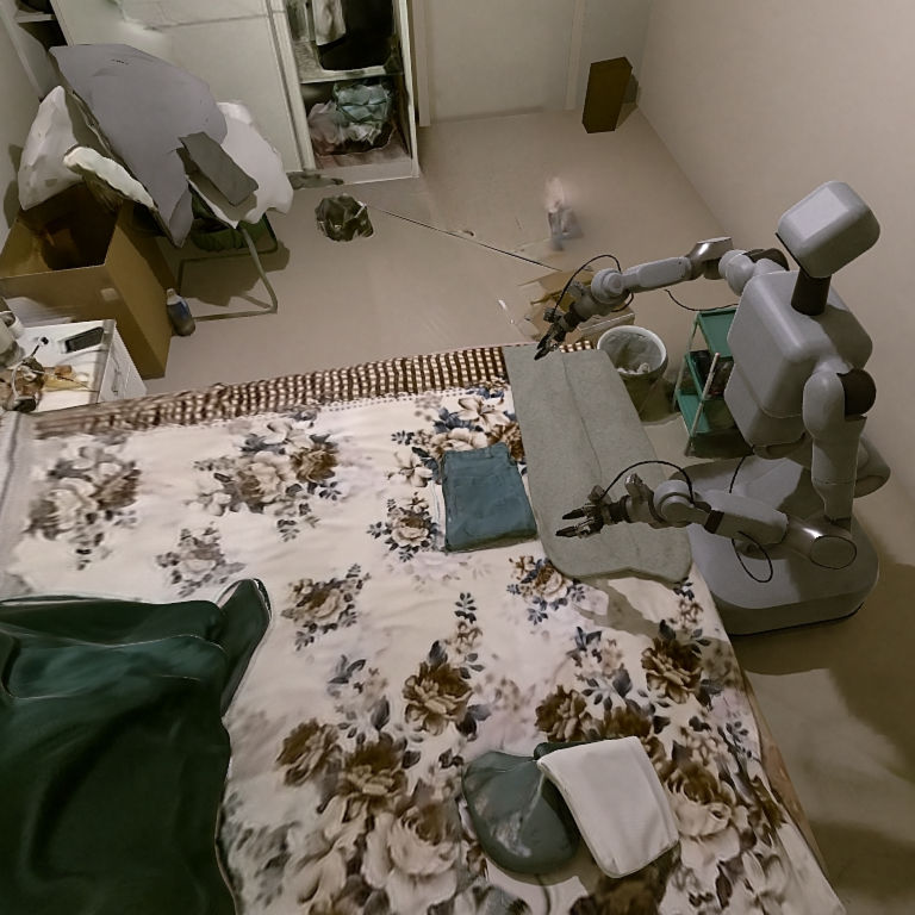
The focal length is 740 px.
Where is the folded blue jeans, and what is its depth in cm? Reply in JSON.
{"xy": [505, 517], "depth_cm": 204.0}
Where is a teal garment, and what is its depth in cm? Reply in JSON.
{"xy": [503, 804], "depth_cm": 154.8}
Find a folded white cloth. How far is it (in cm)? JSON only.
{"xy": [629, 784], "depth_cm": 155.4}
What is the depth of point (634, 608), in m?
1.926
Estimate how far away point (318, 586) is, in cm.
198.6
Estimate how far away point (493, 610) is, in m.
1.920
